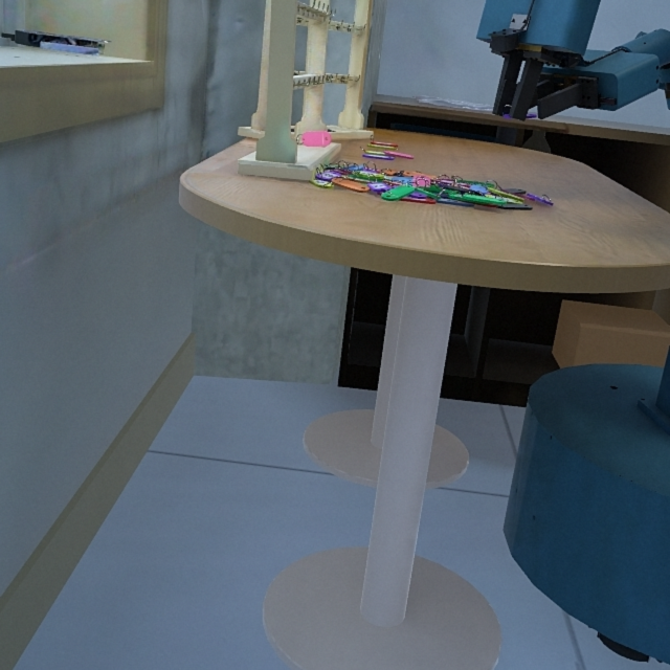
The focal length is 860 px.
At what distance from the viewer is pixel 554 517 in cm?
119.5

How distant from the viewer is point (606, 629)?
1143 millimetres

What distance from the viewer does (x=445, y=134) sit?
2097 millimetres

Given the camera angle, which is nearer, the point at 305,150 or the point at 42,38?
the point at 305,150

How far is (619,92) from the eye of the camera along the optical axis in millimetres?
1040

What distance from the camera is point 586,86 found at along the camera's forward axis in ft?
3.456

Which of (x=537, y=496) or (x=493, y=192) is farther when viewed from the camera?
(x=537, y=496)

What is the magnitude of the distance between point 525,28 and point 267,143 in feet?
1.074

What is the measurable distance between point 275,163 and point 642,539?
0.656 m

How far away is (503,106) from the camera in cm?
104.3

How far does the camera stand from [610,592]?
1.130 meters

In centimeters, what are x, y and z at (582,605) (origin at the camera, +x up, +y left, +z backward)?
(-36.8, -33.7, -116.5)

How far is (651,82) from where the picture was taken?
1.072 metres

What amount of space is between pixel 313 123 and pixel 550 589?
0.754 meters

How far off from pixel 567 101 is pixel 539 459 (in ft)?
1.640

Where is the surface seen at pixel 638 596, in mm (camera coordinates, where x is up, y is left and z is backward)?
(-338, -392, -1106)

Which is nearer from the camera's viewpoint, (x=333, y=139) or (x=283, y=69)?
(x=283, y=69)
